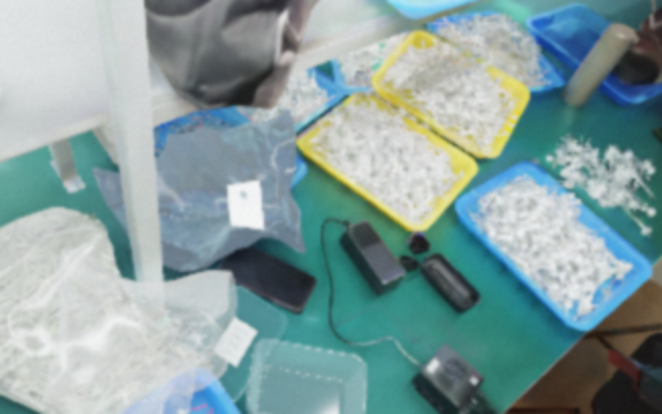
How far is the surface at [616, 408] from me, looking through this camera? Round it. Reply in plain English.

The camera is separated from the surface at [616, 408] by 125 cm.

What depth does the camera see the black box at [453, 380] at? Round it. Reply in plain English.

The distance between the lens and the black box at [453, 380] is 85 cm.

Work out how far the surface at [520, 90] is from the camera's viewpoint. Round it. Reply in plain English.

The camera sees the surface at [520, 90] at a depth of 130 cm.

Relative to the camera, is the surface at [159, 13] farther off than the surface at [457, 218]?

no

